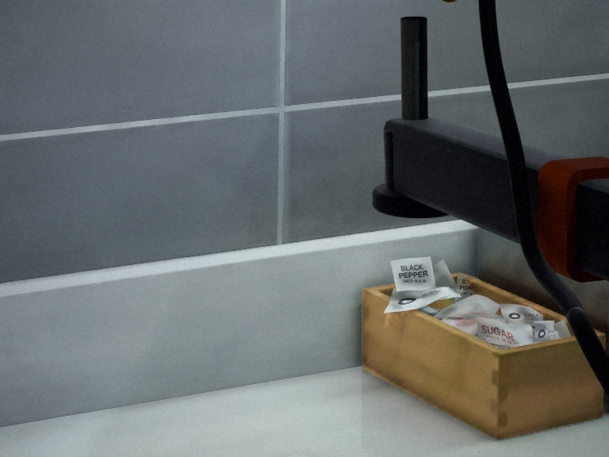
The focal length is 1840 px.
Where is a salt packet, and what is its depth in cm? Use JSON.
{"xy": [517, 316], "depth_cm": 131.6}
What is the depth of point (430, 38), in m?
1.37
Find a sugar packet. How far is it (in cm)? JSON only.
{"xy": [488, 328], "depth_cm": 128.2}
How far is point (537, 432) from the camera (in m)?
1.25
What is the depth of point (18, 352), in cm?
126.4
